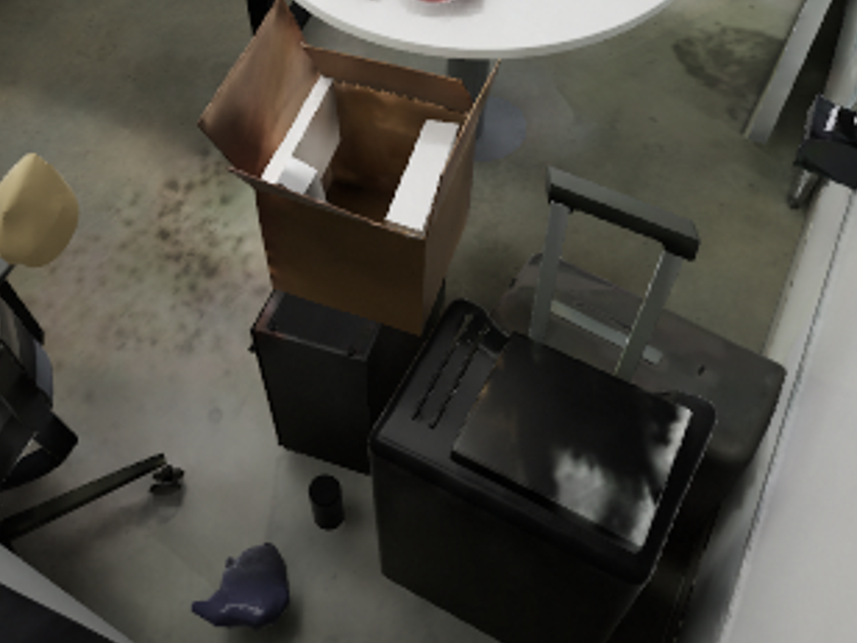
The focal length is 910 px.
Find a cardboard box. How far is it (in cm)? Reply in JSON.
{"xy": [393, 165], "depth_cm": 154.8}
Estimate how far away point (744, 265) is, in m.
2.062
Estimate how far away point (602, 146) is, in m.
2.308
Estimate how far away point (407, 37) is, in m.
1.566
